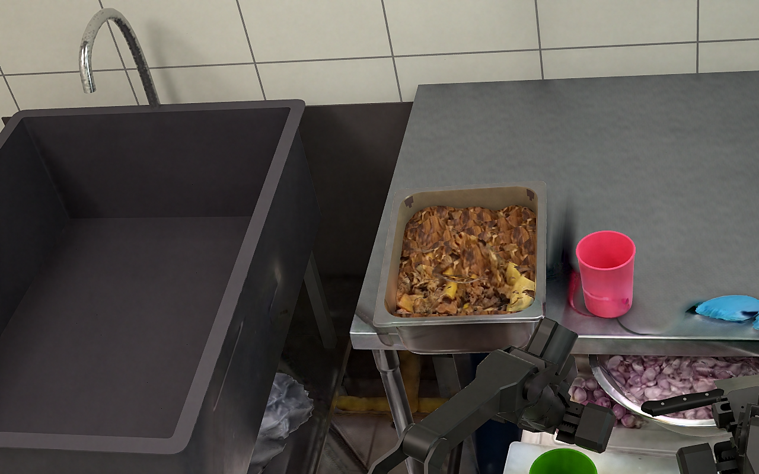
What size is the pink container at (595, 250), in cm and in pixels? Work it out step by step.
Physical size: about 13.7 cm
Edges: (605, 230), (605, 318)
Apparent size = 318 - 230 = 88 px
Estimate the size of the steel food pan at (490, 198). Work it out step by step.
Physical size: about 25.7 cm
Edges: (381, 267), (546, 267)
Apparent size = 546 - 381 = 165 px
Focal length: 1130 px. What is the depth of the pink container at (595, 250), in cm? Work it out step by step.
Distance from the camera = focal length * physical size / apparent size = 1130 * 13.7 / 88 = 175.9 cm
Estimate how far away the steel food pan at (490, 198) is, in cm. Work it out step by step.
Distance from the camera = focal length * physical size / apparent size = 1130 * 25.7 / 165 = 176.0 cm
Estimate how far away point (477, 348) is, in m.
1.730
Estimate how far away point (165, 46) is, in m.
2.401
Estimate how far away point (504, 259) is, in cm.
179.7
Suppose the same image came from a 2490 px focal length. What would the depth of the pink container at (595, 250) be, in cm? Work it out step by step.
Distance from the camera = focal length * physical size / apparent size = 2490 * 13.7 / 88 = 387.6 cm
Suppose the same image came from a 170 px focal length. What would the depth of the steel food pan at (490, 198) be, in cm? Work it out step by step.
Distance from the camera = focal length * physical size / apparent size = 170 * 25.7 / 165 = 26.5 cm
